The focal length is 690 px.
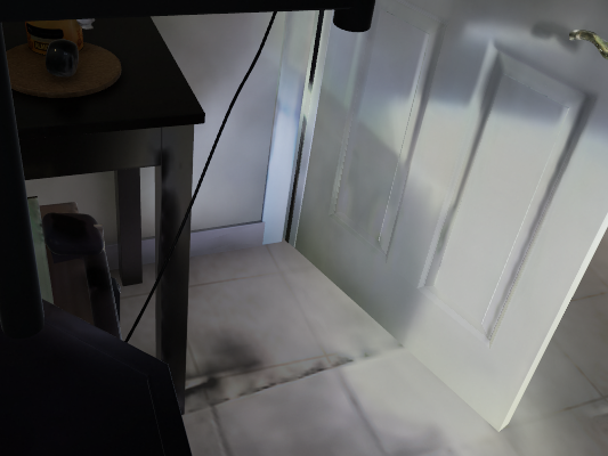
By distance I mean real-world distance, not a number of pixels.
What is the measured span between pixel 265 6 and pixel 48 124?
0.64 m

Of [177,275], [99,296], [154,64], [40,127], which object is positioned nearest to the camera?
[99,296]

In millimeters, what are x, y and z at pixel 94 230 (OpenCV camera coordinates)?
(-221, 3, 729)

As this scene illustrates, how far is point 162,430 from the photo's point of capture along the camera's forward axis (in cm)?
43.6

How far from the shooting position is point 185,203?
113.5cm

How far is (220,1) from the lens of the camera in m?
0.39

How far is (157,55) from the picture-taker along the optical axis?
1161mm

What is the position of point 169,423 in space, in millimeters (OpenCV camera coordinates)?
(-86, 124, 440)

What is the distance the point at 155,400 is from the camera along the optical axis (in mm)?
452

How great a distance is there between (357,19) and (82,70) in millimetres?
740

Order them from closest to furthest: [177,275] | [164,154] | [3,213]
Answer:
[3,213], [164,154], [177,275]

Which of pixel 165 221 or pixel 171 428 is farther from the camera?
pixel 165 221

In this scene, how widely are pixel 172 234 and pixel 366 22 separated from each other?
2.569 ft

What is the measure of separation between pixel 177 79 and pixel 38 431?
76.7cm

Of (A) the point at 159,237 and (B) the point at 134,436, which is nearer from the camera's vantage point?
(B) the point at 134,436

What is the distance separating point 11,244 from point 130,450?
0.486 ft

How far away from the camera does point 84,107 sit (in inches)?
39.30

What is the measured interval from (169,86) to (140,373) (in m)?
0.70

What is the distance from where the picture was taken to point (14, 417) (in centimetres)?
43.4

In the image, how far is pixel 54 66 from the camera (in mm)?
1016

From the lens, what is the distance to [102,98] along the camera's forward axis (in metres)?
1.02

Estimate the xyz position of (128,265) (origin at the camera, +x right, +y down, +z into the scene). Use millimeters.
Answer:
(-438, 92, 1726)

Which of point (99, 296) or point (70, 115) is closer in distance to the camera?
point (99, 296)
